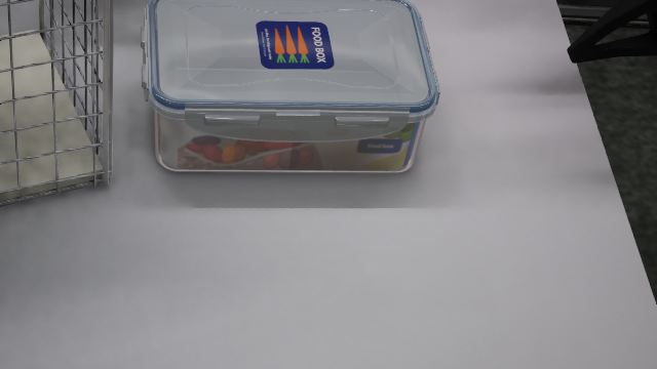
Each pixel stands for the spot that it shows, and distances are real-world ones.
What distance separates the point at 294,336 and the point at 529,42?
35.9cm

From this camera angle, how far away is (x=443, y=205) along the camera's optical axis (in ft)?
3.229

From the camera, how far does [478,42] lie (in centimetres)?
111.5

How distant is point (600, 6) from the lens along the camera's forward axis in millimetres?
2170

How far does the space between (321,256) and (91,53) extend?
19.9 cm

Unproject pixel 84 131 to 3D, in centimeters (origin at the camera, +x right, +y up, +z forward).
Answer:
(-16.6, 3.6, 97.5)

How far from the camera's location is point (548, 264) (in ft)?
3.137

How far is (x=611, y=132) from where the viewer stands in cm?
200.0

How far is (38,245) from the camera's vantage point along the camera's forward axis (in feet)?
3.006

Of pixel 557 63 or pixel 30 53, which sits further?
pixel 557 63

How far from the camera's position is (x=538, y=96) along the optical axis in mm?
1077

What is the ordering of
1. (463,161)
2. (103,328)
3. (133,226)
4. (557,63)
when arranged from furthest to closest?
(557,63)
(463,161)
(133,226)
(103,328)

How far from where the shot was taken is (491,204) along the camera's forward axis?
0.990 m

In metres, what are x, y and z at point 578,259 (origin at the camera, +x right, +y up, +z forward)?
(0.168, -0.051, 0.963)

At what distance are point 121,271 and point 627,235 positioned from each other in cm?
34.6

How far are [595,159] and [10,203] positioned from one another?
0.415 metres

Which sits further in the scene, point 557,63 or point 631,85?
point 631,85

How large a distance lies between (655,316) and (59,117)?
1.388ft

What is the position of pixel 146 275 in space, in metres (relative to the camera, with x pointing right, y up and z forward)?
(-0.116, -0.058, 0.909)

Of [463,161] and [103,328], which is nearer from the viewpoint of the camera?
[103,328]

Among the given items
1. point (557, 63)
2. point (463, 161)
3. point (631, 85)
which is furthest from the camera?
point (631, 85)

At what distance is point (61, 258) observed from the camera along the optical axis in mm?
911

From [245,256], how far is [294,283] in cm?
3.7
